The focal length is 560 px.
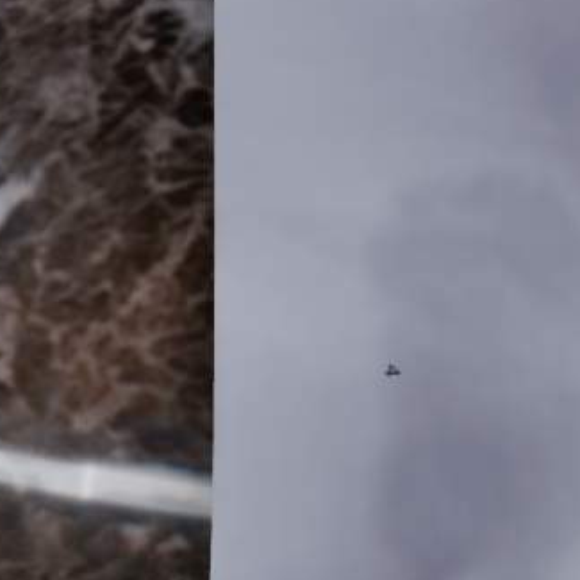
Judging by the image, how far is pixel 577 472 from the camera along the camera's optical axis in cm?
8.3

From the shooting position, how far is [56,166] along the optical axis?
0.074 metres

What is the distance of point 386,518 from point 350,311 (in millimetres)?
30

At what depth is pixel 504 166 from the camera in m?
0.080

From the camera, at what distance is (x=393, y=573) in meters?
0.074

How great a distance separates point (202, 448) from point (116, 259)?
3.0 cm

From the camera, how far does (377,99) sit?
0.249 ft

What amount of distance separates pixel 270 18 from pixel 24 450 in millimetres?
71

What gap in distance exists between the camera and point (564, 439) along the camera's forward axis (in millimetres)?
83

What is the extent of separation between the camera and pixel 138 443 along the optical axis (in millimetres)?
76

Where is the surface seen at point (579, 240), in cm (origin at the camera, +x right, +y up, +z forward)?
(4.7, 1.0, 8.4)

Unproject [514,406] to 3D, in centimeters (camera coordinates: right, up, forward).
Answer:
(3.5, -1.6, 8.0)

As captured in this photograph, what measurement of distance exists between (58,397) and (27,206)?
0.028 m

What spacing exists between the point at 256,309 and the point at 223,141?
0.022m

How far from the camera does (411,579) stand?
0.246 feet

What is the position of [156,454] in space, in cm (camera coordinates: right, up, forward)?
(-1.9, -2.4, 7.6)

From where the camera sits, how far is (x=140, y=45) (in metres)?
0.076
